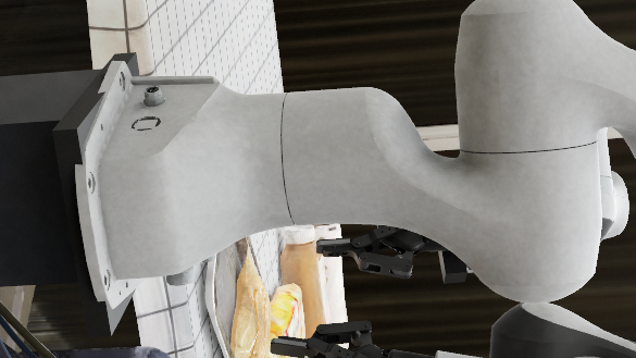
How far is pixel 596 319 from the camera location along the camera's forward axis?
9.034 ft

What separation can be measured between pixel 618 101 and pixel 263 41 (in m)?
0.914

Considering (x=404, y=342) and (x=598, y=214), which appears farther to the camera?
(x=404, y=342)

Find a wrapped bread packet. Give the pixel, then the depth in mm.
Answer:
(244,331), 1763 mm

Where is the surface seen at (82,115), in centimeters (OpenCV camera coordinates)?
(-17.9, -4.8, 123.0)

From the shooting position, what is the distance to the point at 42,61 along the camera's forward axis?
2756mm

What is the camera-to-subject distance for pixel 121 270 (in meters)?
1.253

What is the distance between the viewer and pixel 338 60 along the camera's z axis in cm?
273.9

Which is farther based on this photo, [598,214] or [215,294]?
[215,294]

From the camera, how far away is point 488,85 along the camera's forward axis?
1.264 metres

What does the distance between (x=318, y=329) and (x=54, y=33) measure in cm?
113.8

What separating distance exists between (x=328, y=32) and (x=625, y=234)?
24.44 inches

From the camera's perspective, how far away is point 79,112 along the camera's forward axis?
1238 mm

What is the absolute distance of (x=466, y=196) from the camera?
50.16 inches

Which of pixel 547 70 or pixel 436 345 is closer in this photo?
pixel 547 70

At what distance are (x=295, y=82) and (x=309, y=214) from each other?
1495 mm

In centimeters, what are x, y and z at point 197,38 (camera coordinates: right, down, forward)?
(-12.8, -14.8, 171.6)

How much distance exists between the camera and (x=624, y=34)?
8.754 ft
